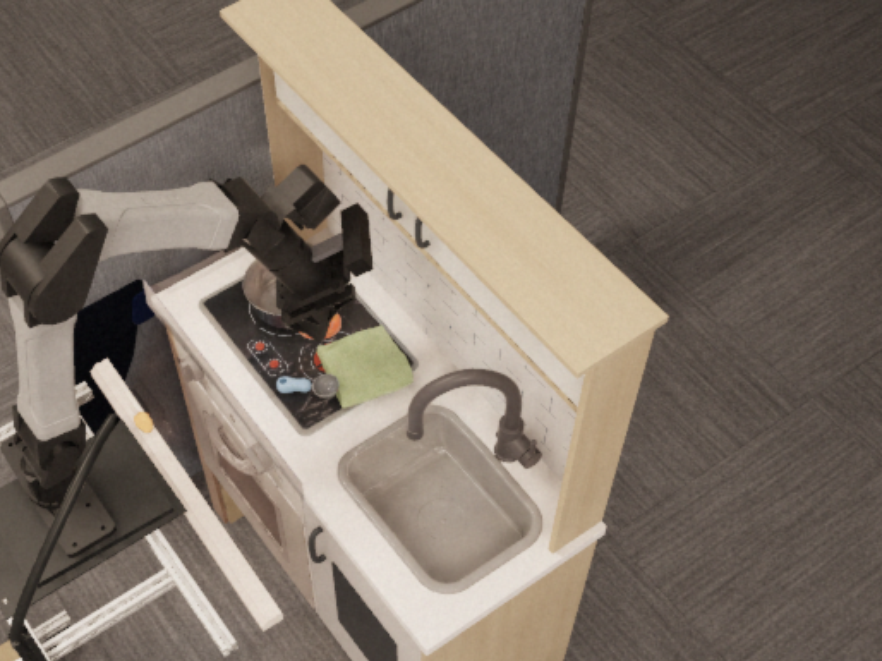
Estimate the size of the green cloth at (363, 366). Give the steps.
True size ≈ 9.8 cm
Edges: (336, 376), (403, 352)
Apparent size = √((403 - 336)² + (376 - 352)²) = 71 px
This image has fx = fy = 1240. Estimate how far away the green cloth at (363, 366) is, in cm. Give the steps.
Depth = focal length · true size / apparent size = 1240 · 9.8 / 71 = 171.2 cm
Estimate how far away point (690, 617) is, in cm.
216.1
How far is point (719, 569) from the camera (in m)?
2.208
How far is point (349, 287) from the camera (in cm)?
153.9
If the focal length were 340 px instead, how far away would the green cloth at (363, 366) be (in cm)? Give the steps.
Depth = focal length · true size / apparent size = 340 · 9.8 / 71 = 46.9 cm
